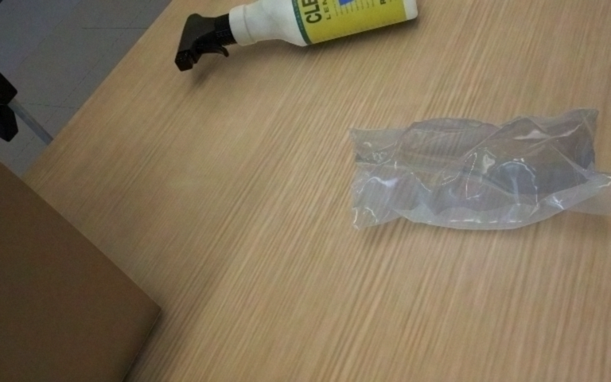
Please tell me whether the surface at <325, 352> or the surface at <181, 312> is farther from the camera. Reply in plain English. Of the surface at <325, 352> and the surface at <181, 312>, the one sitting further away is the surface at <181, 312>.
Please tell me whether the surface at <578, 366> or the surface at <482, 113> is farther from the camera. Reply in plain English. Of the surface at <578, 366> and the surface at <482, 113>, the one sitting further away is the surface at <482, 113>.
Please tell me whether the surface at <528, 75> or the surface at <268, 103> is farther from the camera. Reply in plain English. Of the surface at <528, 75> and the surface at <268, 103>, the one sitting further away is the surface at <268, 103>.
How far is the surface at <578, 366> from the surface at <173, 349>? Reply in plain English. The segment joining the surface at <578, 366> and the surface at <173, 349> has a length of 26.4 cm.
